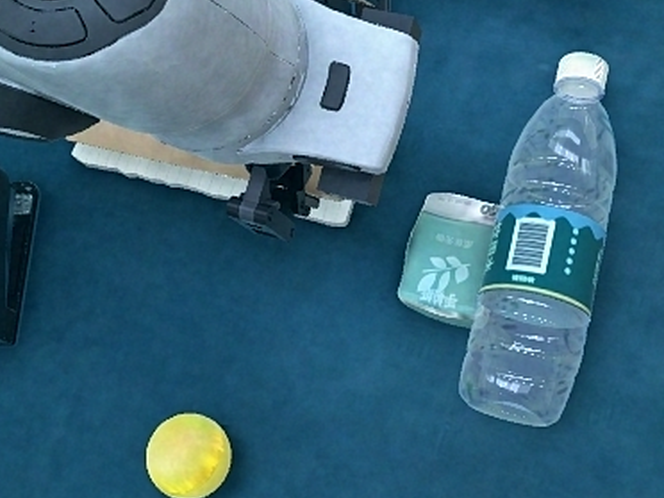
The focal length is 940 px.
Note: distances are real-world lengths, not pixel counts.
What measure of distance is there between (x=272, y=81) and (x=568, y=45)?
326mm

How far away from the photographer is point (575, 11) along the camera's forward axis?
0.657 meters

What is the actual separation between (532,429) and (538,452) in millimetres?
14

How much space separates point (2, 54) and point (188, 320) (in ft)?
1.154

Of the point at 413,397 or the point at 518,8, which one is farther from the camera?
the point at 518,8

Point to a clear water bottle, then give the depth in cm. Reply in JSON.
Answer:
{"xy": [532, 365], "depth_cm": 51.7}

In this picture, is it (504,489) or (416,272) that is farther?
(416,272)

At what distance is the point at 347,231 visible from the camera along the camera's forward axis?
0.632 meters

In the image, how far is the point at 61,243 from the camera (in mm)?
670

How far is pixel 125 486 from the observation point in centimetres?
60.0

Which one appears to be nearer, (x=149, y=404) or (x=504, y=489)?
(x=504, y=489)

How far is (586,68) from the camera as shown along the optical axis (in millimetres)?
588

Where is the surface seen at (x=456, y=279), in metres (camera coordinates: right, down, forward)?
(0.077, 0.019, 0.588)

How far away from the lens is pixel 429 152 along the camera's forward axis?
0.641 m

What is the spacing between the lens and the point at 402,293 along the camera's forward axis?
591mm

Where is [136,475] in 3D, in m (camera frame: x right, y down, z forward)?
(-0.125, 0.145, 0.601)

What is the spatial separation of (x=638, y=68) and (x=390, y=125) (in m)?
0.286

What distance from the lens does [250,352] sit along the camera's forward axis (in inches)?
24.23

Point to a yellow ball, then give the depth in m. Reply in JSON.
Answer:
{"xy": [182, 463], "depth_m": 0.548}
